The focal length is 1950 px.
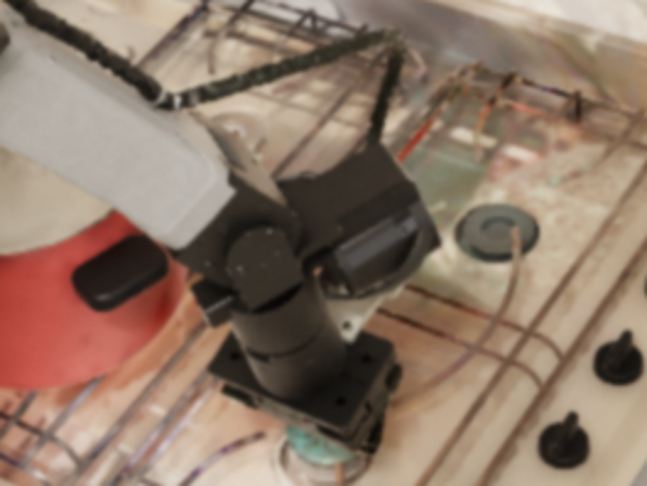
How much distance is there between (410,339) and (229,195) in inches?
14.55

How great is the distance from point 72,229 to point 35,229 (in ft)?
0.075

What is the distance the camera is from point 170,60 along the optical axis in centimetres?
159.3

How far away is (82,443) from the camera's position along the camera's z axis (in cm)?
130.8

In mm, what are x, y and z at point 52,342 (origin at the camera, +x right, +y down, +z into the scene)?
(-173, 64, 1241)

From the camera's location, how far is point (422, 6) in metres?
1.538

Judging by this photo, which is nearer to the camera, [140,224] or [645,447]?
[140,224]

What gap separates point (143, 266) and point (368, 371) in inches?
6.06

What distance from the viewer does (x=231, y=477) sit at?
50.36 inches

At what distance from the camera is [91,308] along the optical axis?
3.902 ft

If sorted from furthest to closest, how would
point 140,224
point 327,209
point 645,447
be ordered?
1. point 645,447
2. point 327,209
3. point 140,224

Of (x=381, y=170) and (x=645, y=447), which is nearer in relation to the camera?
(x=381, y=170)

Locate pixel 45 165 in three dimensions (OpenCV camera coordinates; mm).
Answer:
(-137, -38, 956)

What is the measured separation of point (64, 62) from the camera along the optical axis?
3.070 feet

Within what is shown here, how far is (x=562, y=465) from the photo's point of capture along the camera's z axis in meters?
1.257

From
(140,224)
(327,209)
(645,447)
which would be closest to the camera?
(140,224)

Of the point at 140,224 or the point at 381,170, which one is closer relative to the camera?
the point at 140,224

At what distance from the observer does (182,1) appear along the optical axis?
1.635 metres

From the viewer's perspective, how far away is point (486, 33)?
59.84 inches

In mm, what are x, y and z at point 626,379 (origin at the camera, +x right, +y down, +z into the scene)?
(199, 90, 1303)

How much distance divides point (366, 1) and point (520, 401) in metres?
0.410

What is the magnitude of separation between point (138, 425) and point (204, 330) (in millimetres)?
83

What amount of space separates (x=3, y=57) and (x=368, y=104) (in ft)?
2.183
